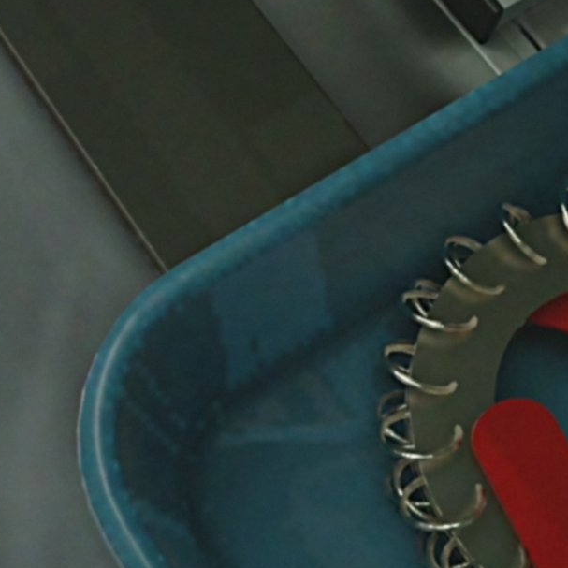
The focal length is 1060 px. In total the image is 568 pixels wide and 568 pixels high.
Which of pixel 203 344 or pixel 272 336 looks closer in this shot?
pixel 203 344

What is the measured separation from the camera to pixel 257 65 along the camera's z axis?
1.055 ft

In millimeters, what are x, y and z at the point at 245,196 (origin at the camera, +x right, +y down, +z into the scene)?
(-11, -25, 306)

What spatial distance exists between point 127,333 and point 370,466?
9.5cm

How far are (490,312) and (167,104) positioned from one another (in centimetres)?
11.3

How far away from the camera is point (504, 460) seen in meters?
0.257

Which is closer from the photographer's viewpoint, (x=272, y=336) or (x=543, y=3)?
(x=272, y=336)

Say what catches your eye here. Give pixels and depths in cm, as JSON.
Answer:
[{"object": "dark phone", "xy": [126, 61], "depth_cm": 31.8}]

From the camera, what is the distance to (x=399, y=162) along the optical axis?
0.792 ft

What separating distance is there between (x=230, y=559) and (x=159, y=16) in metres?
0.163

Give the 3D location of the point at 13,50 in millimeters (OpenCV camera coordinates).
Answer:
(-81, -70, 316)

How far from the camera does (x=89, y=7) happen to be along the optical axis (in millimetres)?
323

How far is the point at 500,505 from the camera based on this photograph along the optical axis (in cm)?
25.5

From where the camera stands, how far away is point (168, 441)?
0.263m

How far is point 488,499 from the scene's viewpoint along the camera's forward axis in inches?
10.06

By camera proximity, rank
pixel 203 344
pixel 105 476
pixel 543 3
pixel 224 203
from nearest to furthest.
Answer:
pixel 105 476 → pixel 203 344 → pixel 224 203 → pixel 543 3

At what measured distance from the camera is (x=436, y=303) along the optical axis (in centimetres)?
27.2

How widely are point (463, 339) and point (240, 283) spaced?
6.5 centimetres
